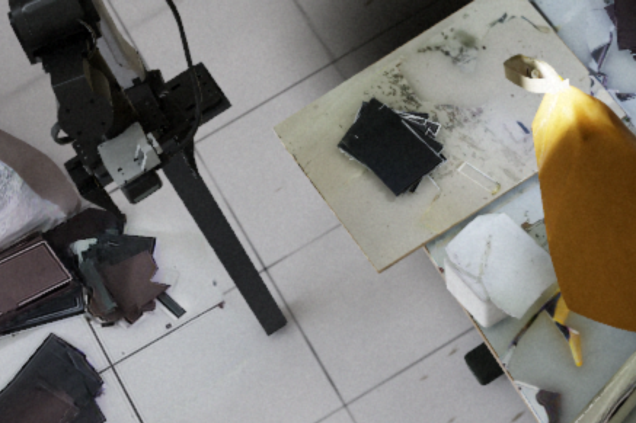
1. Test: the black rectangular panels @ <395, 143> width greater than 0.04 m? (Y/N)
Y.
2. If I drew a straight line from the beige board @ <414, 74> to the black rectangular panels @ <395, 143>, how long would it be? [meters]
0.11
